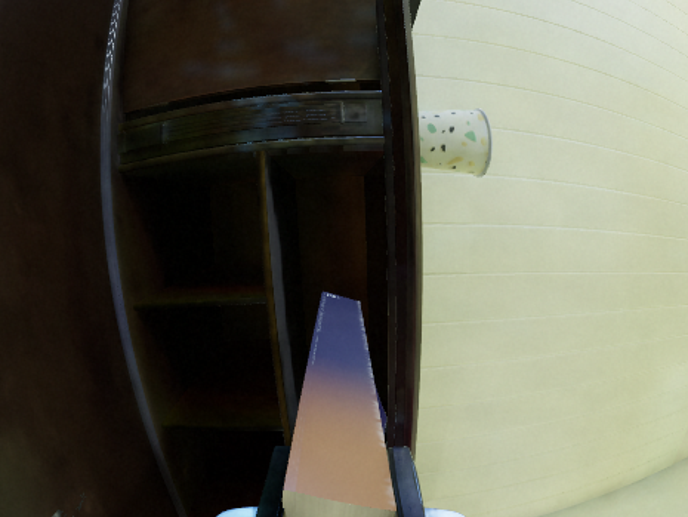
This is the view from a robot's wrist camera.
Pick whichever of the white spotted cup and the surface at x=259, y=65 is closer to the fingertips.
The surface at x=259, y=65.

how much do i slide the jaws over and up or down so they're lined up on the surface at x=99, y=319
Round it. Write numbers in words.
Left nineteen centimetres; up one centimetre.

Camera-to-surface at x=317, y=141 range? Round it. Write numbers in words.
Twenty-five centimetres.

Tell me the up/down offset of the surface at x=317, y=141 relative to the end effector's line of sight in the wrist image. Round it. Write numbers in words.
Up thirteen centimetres.

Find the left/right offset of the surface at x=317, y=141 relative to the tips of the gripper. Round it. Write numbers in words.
Left two centimetres.

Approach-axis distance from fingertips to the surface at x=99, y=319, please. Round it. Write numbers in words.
Thirteen centimetres.

